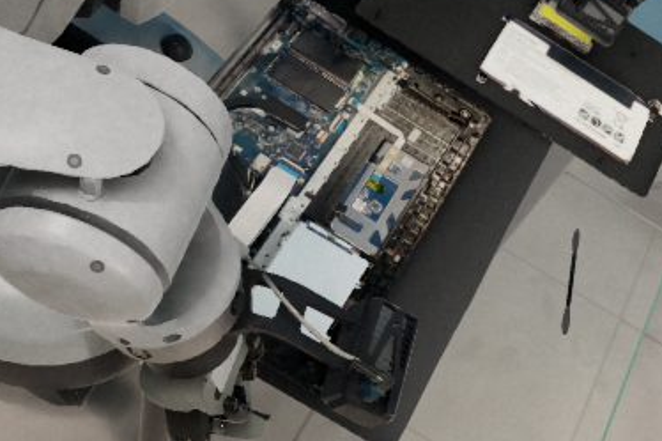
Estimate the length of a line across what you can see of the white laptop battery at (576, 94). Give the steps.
True size ≈ 19.2 cm
Edge pixels: (492, 46), (642, 132)
Size in pixels = √((642 - 492)² + (132 - 46)²) = 173 px
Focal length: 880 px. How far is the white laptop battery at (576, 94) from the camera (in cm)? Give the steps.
Distance = focal length · true size / size in pixels = 880 · 19.2 / 173 = 97.7 cm
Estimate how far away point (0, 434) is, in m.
1.365
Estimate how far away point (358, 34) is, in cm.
89.6
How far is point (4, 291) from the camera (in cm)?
111.3
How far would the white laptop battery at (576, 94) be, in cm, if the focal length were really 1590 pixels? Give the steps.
Distance = focal length · true size / size in pixels = 1590 · 19.2 / 173 = 176.5 cm
